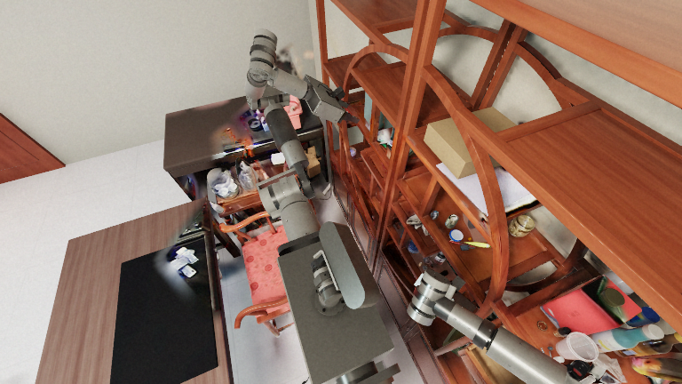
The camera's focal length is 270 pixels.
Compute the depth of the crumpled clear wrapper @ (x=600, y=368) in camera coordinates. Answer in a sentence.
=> I'd say 658 millimetres.
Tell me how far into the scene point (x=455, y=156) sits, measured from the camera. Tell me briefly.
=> Around 766 millimetres.
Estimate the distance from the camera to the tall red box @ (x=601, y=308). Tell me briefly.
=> Roughly 595 millimetres from the viewpoint.
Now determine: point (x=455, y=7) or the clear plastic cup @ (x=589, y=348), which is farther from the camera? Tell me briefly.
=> Probably point (x=455, y=7).
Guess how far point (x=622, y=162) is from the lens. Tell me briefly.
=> About 545 millimetres from the camera.
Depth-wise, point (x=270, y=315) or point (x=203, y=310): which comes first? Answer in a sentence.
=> That would be point (x=203, y=310).
